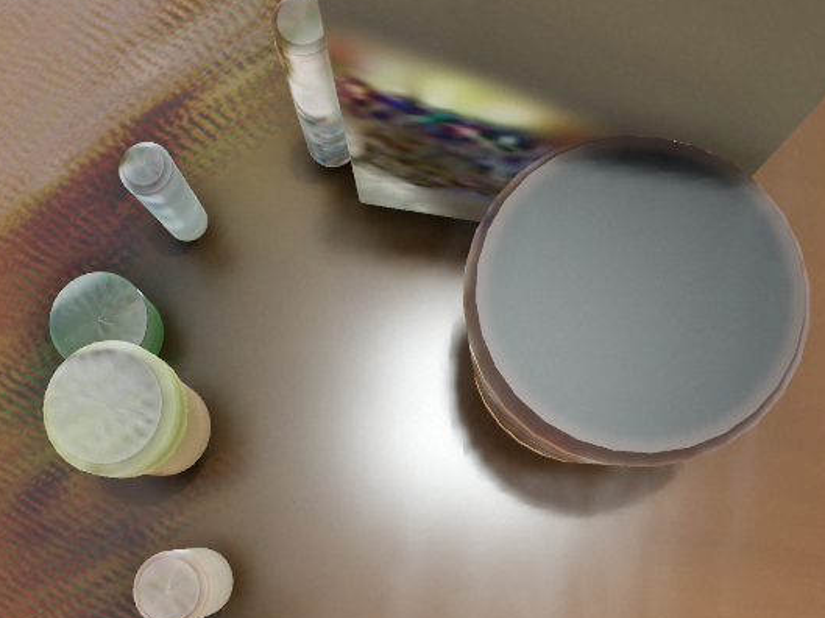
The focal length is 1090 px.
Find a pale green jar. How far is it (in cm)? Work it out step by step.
Location: (127, 420)
Edges: (127, 341), (127, 477)
Span in pixels = 477 - 341 = 136 px
Physical span ≈ 3.8 cm
Distance from the camera = focal length · physical span / span in pixels = 1090 · 3.8 / 136 = 30.5 cm
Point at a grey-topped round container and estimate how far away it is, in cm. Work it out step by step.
Location: (694, 317)
Edges: (463, 301), (809, 301)
Span in pixels = 809 - 463 = 346 px
Physical span ≈ 8.2 cm
Distance from the camera = focal length · physical span / span in pixels = 1090 · 8.2 / 346 = 25.8 cm
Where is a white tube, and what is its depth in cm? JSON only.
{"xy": [177, 200], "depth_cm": 33.7}
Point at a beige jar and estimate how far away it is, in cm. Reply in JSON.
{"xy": [175, 596], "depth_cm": 31.4}
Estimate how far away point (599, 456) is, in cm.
25.9
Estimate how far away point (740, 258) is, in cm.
26.1
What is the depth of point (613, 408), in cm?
25.8
